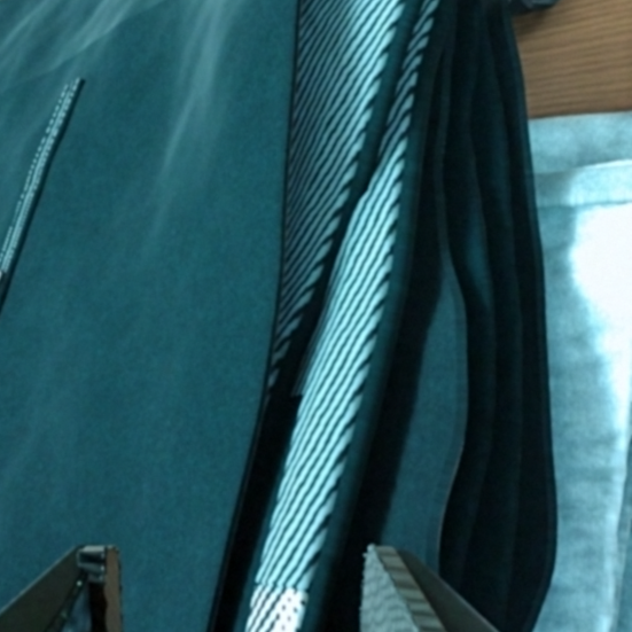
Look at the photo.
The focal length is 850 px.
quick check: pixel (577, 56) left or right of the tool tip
right
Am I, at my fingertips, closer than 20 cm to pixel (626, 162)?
yes
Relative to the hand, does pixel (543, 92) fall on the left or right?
right
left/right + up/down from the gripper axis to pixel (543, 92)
7.8 cm to the right; 3.0 cm up
